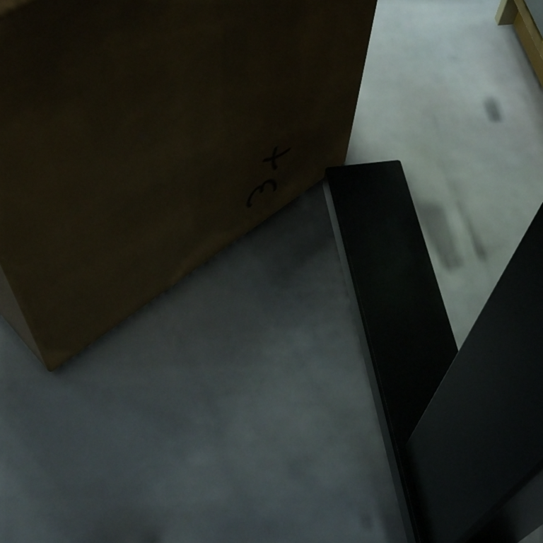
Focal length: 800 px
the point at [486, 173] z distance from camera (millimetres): 756
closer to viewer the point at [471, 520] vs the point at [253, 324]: point at [471, 520]
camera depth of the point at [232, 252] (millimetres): 695
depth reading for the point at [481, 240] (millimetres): 715
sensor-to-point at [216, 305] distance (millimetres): 667
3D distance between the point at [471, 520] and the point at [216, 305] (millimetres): 293
